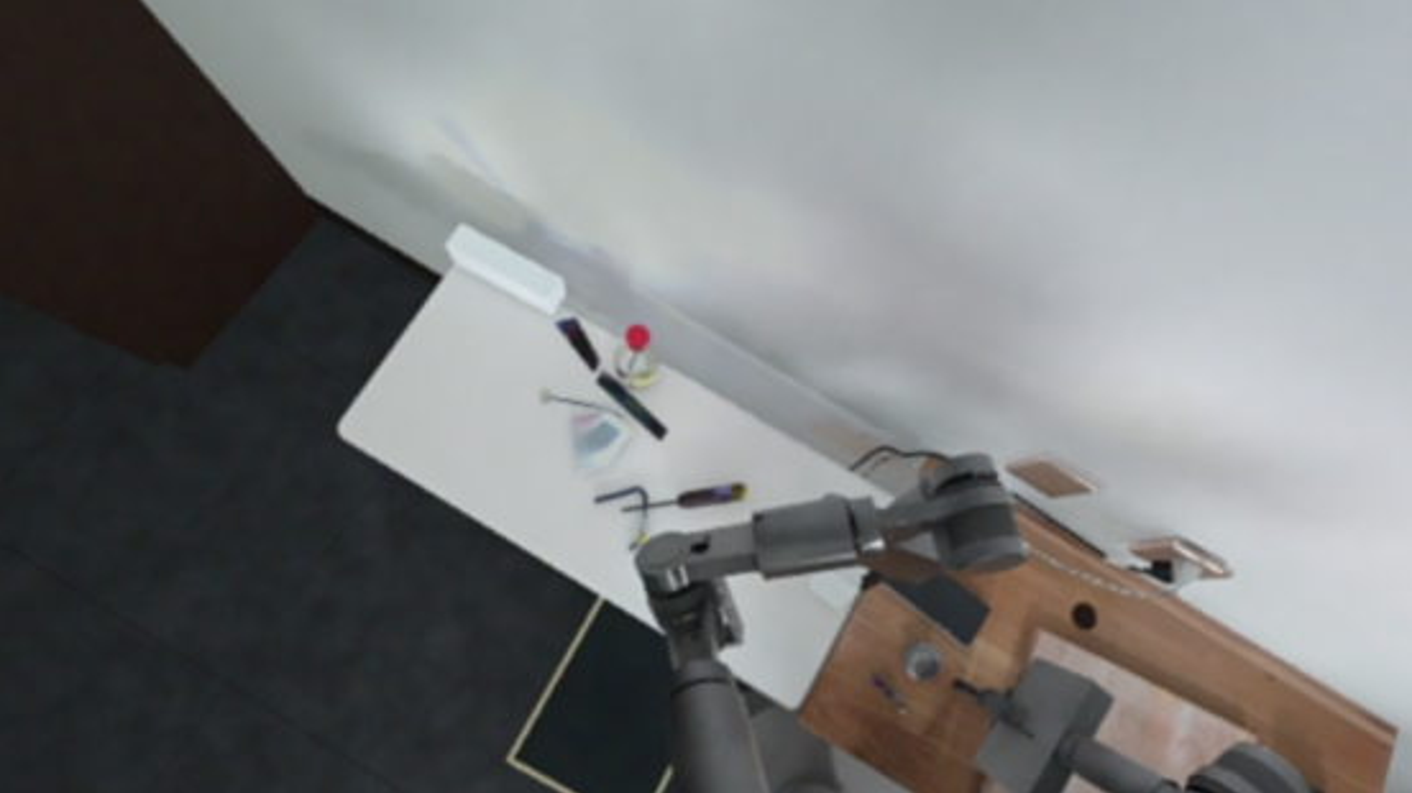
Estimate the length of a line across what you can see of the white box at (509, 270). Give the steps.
Physical size ≈ 19.7 cm
Edges: (450, 238), (562, 299)
Apparent size = sqrt((562 - 450)^2 + (299 - 238)^2) = 128 px
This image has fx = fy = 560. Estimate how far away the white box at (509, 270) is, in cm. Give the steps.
Depth = focal length * physical size / apparent size = 560 * 19.7 / 128 = 86.2 cm
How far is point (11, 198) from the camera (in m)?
1.063
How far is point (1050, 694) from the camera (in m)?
0.703
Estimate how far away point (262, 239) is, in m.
1.570
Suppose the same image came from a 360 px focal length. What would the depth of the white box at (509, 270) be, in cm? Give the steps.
Depth = focal length * physical size / apparent size = 360 * 19.7 / 128 = 55.4 cm
